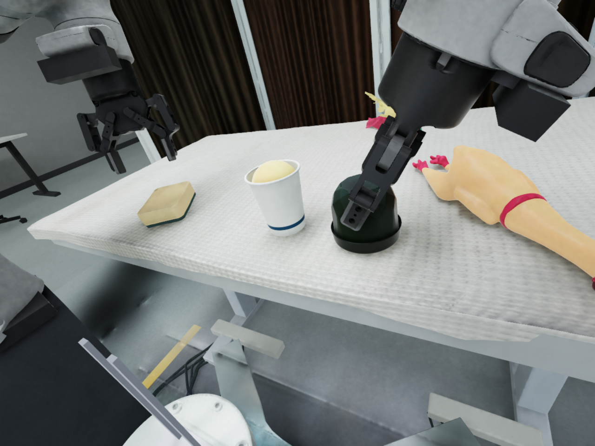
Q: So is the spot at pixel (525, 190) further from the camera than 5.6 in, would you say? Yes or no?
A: Yes
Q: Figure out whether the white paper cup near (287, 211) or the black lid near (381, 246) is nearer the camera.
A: The black lid
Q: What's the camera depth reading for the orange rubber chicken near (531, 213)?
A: 10.7 in
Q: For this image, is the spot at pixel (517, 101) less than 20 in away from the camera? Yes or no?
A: Yes
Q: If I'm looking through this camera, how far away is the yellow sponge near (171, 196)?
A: 20.2 in
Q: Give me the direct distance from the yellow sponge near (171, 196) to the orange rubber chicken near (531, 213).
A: 20.5 in
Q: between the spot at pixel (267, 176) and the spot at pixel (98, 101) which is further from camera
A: The spot at pixel (98, 101)
